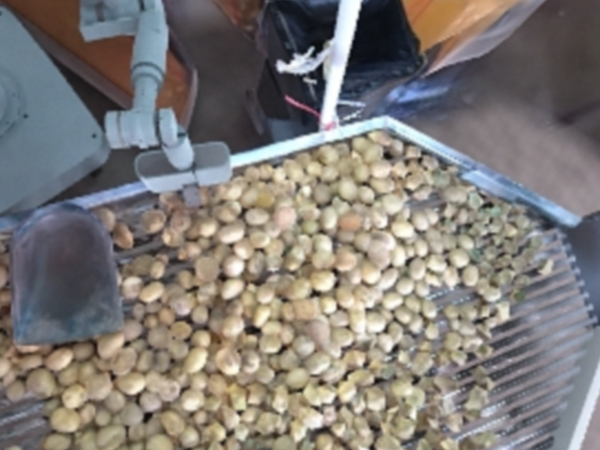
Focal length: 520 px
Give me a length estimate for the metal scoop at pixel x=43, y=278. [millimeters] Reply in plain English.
A ruler laid along the metal scoop at pixel x=43, y=278 would read about 254 millimeters.

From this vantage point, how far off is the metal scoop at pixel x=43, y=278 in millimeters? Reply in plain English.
The camera sees the metal scoop at pixel x=43, y=278 at a depth of 977 millimeters.

